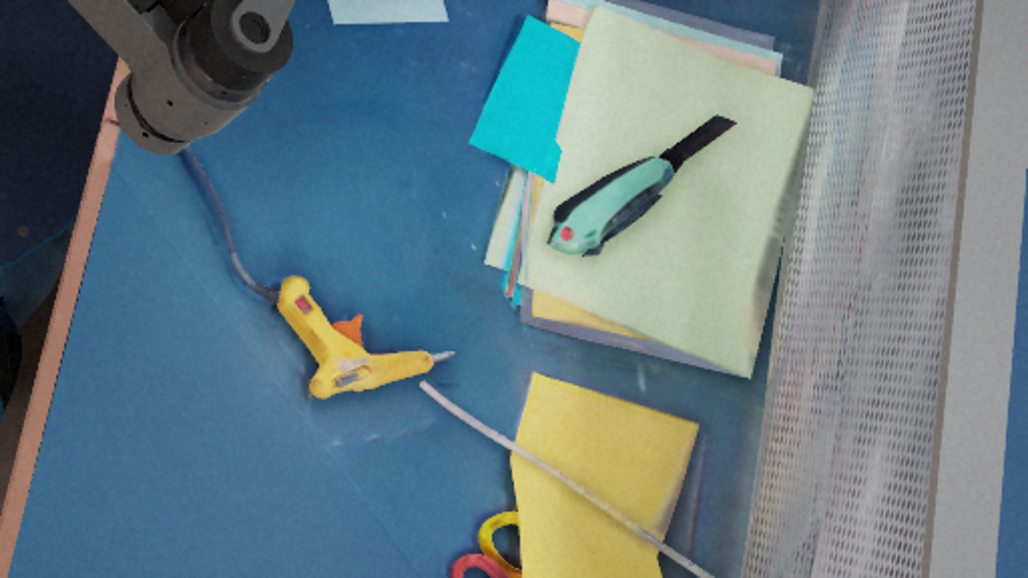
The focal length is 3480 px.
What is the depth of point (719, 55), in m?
3.064
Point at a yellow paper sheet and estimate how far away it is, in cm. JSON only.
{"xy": [611, 466], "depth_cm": 281.8}
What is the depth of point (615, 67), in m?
3.011
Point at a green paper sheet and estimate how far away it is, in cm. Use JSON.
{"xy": [741, 185], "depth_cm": 299.3}
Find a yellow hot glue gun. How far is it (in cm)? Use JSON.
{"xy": [338, 356], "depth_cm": 275.7}
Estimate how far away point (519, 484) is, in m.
2.772
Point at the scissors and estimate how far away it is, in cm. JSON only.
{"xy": [494, 566], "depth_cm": 273.2}
